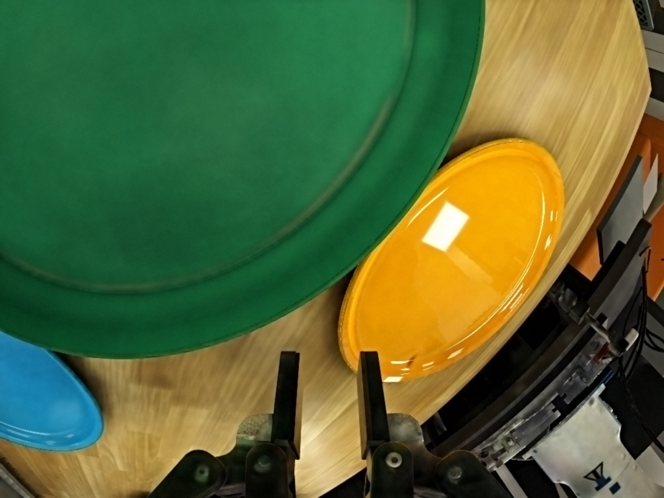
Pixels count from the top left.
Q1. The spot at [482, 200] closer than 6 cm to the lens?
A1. No

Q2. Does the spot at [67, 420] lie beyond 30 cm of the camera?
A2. No

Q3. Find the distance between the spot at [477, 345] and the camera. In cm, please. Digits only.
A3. 22.2

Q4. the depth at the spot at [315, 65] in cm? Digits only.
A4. 7.2

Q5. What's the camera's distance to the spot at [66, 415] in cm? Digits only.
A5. 12.1

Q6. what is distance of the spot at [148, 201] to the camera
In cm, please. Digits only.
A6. 7.4

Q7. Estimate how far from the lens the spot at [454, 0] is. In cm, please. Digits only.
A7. 6.1

